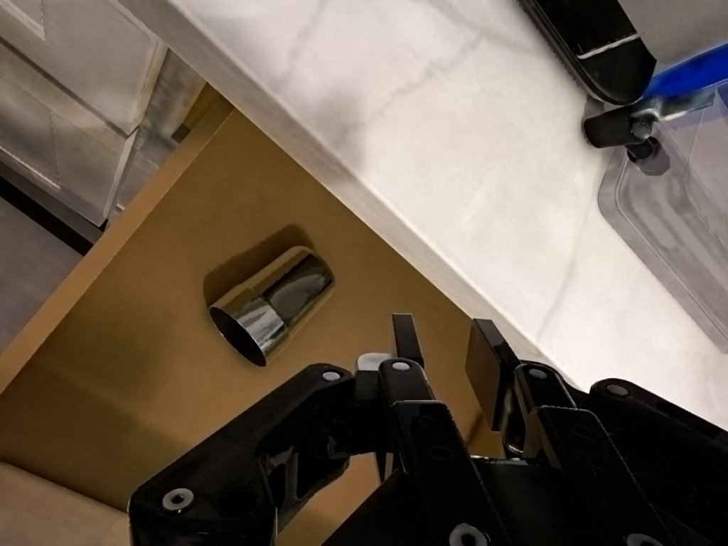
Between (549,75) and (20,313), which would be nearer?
(549,75)

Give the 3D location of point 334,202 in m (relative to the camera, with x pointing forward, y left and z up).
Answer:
(0.493, 0.031, 0.073)

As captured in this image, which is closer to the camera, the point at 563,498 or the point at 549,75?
the point at 563,498

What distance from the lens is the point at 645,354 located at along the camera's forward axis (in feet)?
1.363

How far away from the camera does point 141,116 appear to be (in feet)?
1.386

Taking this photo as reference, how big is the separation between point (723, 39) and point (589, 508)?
352 mm

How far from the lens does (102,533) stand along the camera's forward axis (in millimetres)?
315

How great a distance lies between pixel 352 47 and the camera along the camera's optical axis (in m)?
0.275

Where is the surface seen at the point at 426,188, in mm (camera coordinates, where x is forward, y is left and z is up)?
(297, -39, 53)

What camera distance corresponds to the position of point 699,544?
3.05 inches

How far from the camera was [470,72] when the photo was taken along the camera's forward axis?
1.065 feet

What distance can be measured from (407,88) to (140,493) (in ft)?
0.891

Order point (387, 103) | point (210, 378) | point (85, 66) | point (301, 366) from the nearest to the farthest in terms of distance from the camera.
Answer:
point (387, 103)
point (85, 66)
point (210, 378)
point (301, 366)

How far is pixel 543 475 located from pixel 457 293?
24.6 centimetres

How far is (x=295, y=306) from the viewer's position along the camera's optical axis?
0.395 m

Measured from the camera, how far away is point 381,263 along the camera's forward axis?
1.703ft

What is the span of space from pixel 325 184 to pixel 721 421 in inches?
18.73

